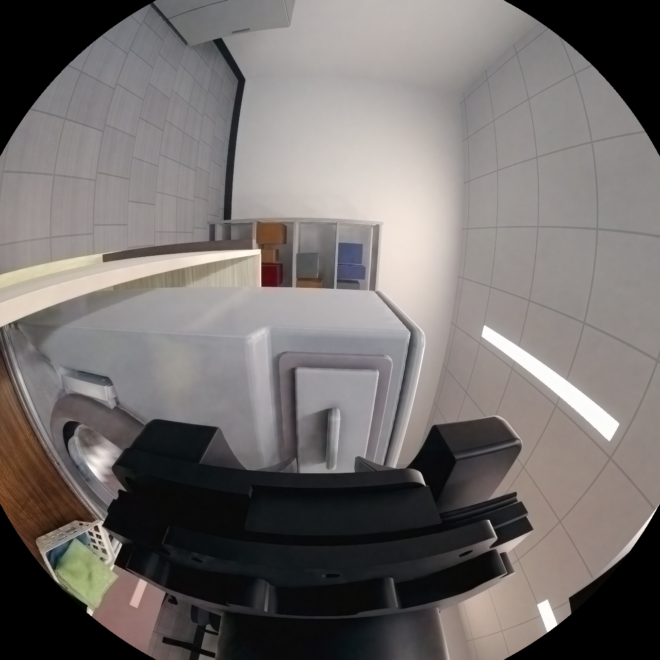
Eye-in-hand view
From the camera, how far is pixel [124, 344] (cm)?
13.0

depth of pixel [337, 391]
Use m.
0.150

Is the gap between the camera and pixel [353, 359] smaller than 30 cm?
yes

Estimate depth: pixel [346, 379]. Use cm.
14.7

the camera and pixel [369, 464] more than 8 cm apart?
yes

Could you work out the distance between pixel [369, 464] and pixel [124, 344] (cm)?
16.4

